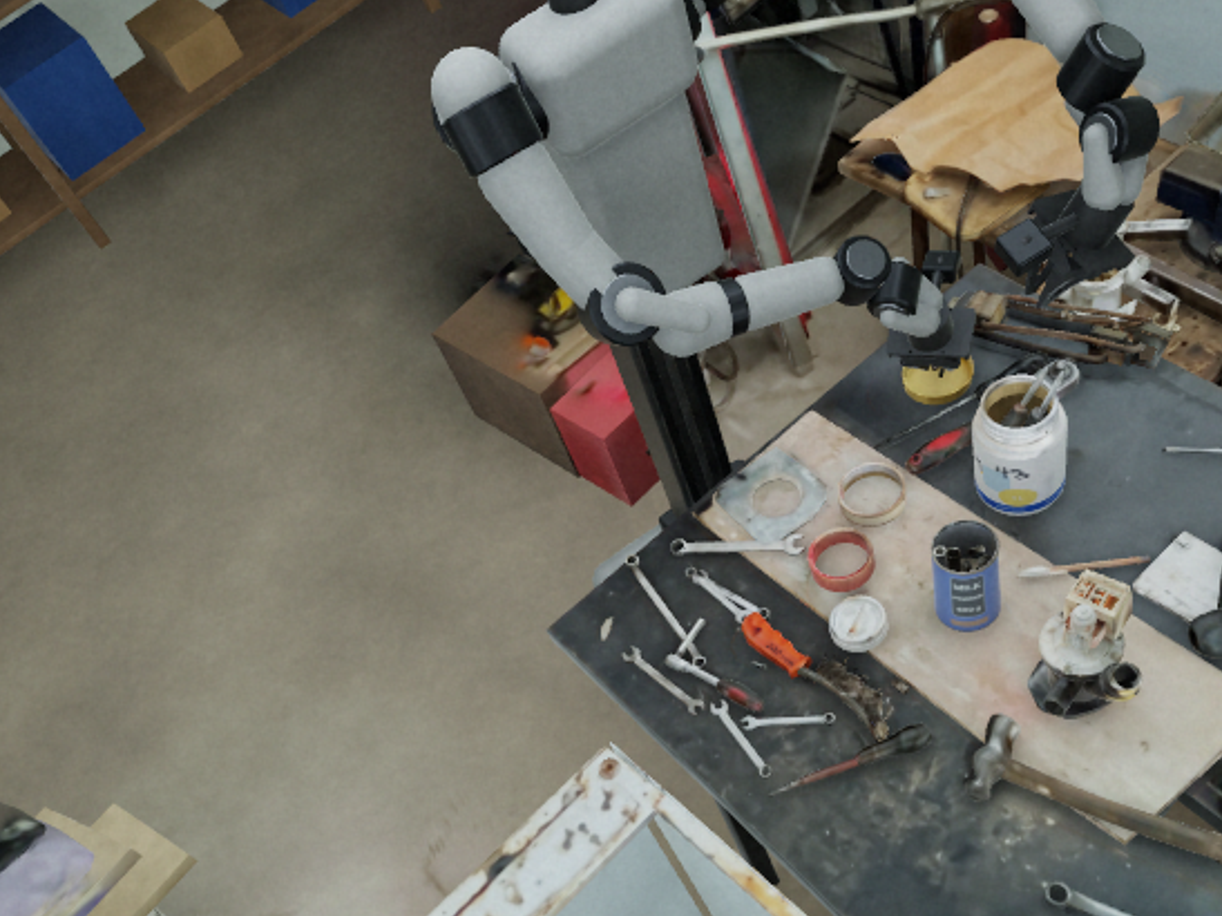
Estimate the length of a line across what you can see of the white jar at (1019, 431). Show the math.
Real span ≈ 16.7 cm
Edges: (1019, 375), (1019, 516)
Span in the image = 516 − 375 = 141 px
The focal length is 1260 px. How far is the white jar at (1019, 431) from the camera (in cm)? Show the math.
Distance from the camera = focal length × real span ÷ span in the image = 1260 × 16.7 ÷ 141 = 149.2 cm
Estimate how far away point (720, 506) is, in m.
1.64
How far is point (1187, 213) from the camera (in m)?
1.77
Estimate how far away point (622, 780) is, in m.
1.48
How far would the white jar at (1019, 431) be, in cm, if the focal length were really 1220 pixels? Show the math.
Distance from the camera = focal length × real span ÷ span in the image = 1220 × 16.7 ÷ 141 = 144.5 cm
